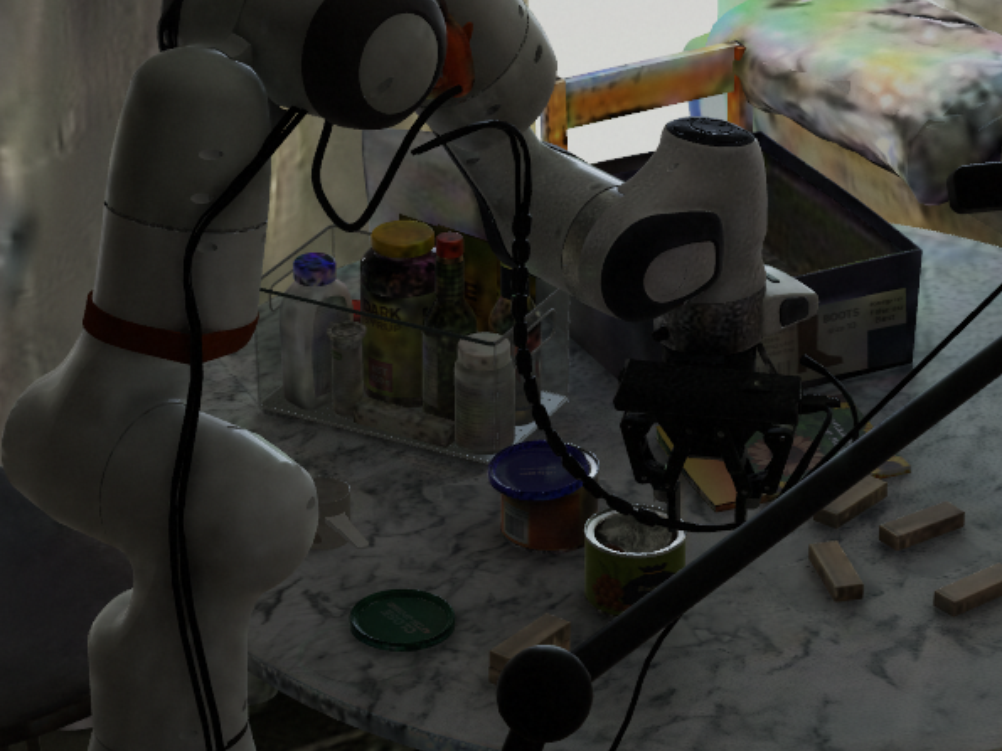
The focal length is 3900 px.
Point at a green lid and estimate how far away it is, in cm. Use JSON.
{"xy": [428, 622], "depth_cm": 320.5}
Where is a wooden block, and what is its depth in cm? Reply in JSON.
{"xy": [832, 573], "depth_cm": 326.2}
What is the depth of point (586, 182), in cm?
293.8
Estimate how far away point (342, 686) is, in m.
3.125
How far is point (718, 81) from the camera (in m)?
4.664
